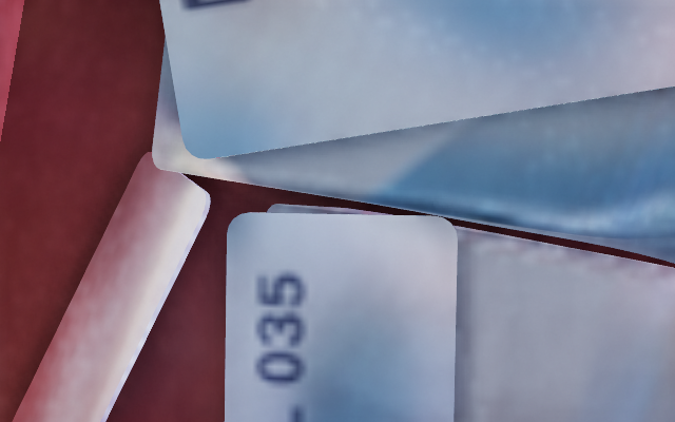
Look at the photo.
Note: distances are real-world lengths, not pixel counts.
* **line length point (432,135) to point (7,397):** 4.2 in
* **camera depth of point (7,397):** 6.2 in
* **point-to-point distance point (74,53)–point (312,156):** 2.6 in
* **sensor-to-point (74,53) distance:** 6.1 in
